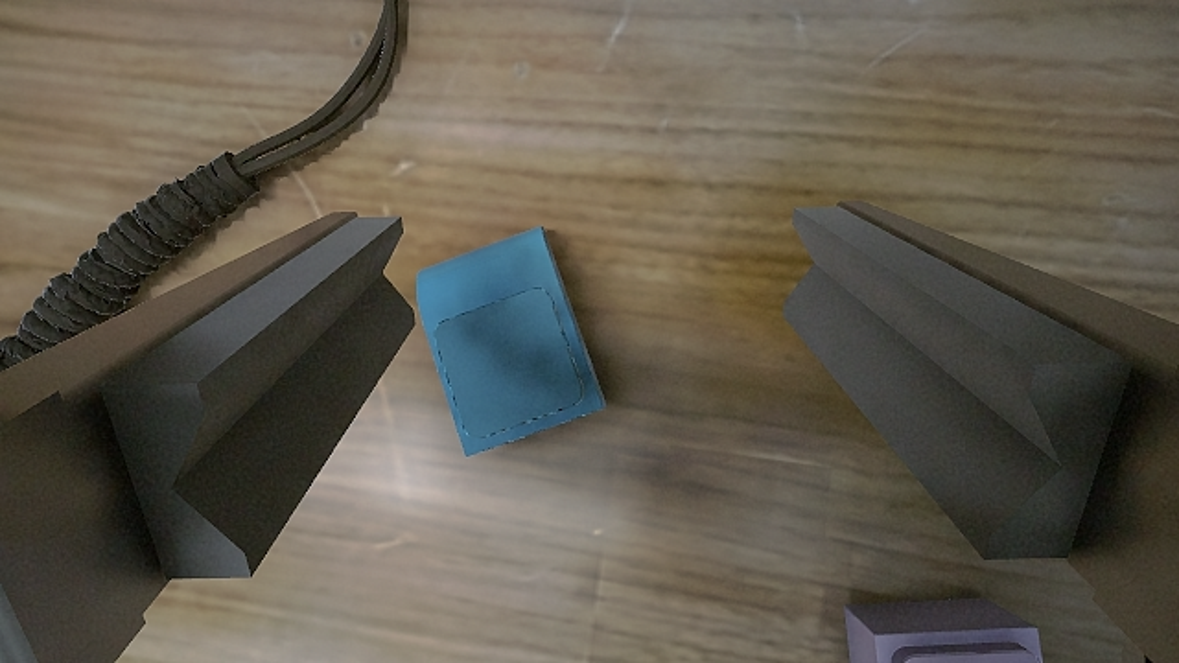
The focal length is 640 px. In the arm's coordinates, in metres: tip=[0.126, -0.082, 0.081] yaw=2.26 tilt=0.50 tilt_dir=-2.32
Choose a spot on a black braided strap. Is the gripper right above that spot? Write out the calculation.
Black braided strap: at (104, 271)
Where the gripper would land: (607, 292)
Offset right in the image ≈ -0.121 m
Offset up in the image ≈ 0.007 m
Image right, in the arm's axes = (cos(yaw), sin(yaw)) = (cos(2.26), sin(2.26)) = (-0.636, 0.772)
Image up, in the arm's axes = (-sin(yaw), cos(yaw)) = (-0.772, -0.636)
Move = offset right × image right + offset up × image up = -0.121 × (-0.636, 0.772) + 0.007 × (-0.772, -0.636) = (0.072, -0.098) m
Target = tip + move = (0.126, -0.082) + (0.072, -0.098) = (0.198, -0.180) m
Distance to move = √(0.072² + (-0.098)²) = 0.122 m
Lined up (within 0.02 m)? 0.122 ≥ 0.02, so no
